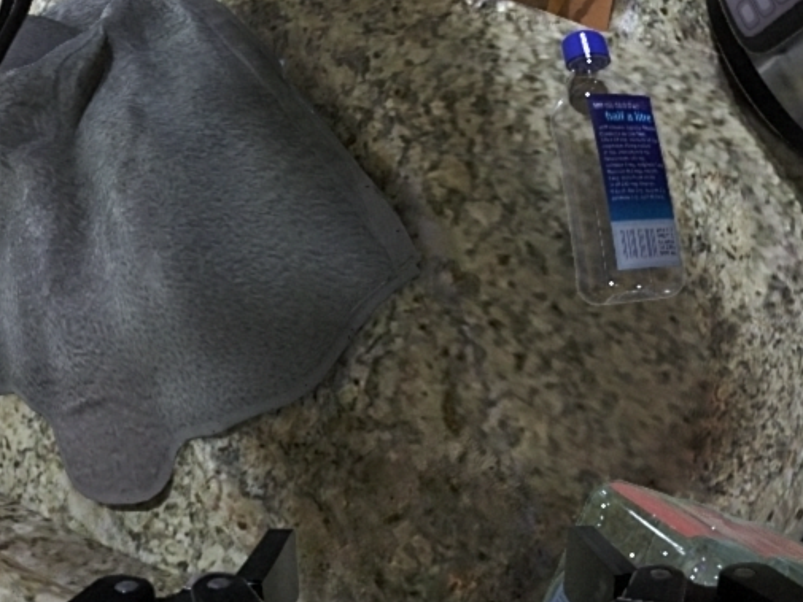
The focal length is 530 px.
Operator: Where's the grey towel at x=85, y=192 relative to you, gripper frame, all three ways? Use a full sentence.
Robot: The arm brings its fingertips to the grey towel at x=85, y=192 by translating the gripper 0.210 m to the left, 0.159 m up and 0.138 m forward.
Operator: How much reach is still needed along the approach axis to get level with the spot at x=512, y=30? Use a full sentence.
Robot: The along-axis distance from the fingertips to the spot at x=512, y=30 works out to 0.182 m.
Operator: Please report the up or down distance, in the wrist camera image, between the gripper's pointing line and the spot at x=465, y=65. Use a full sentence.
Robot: From the hand camera's perspective, the spot at x=465, y=65 is offset from the gripper centerline by 0.255 m up.
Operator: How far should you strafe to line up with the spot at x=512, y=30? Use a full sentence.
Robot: The left-right offset of the spot at x=512, y=30 with respect to the end effector is 0.071 m to the right.
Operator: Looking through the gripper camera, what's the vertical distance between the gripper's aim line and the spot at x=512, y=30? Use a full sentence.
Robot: Aligning the fingers with the spot at x=512, y=30, as seen in the wrist camera, takes a vertical move of 0.288 m up.
